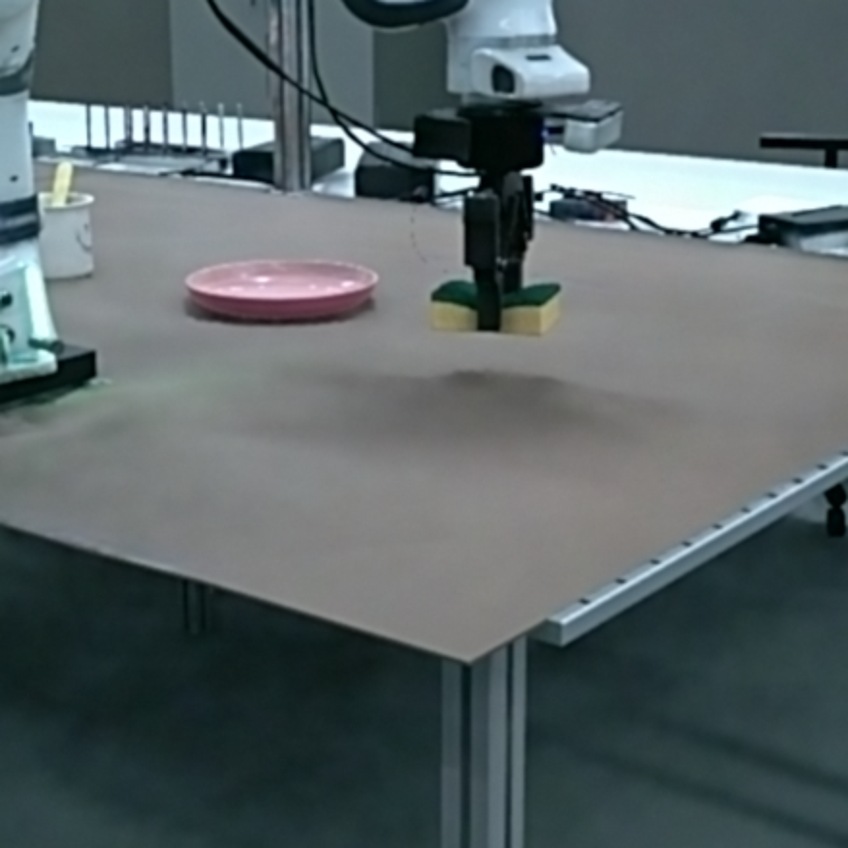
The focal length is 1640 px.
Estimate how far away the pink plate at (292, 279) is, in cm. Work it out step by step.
True span ≈ 18.6 cm
Opposite edges: (189, 289), (372, 289)
Span in the image = 372 - 189 = 183 px
Distance = focal length × true span / span in the image = 1640 × 18.6 / 183 = 166.7 cm
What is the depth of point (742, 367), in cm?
144.5
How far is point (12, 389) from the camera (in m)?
1.32
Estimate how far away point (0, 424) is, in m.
1.28
